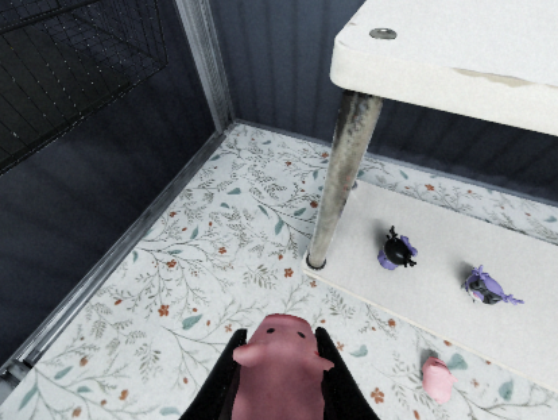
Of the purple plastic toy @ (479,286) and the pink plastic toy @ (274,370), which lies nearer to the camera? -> The pink plastic toy is nearer.
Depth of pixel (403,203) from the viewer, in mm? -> Somewhere near 375 mm.
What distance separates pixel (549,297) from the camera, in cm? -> The depth is 29.0 cm.
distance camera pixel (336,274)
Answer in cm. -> Maybe 31.7 cm.
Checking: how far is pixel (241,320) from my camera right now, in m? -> Approximately 0.352 m.
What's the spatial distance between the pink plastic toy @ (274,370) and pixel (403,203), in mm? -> My estimate is 378 mm.
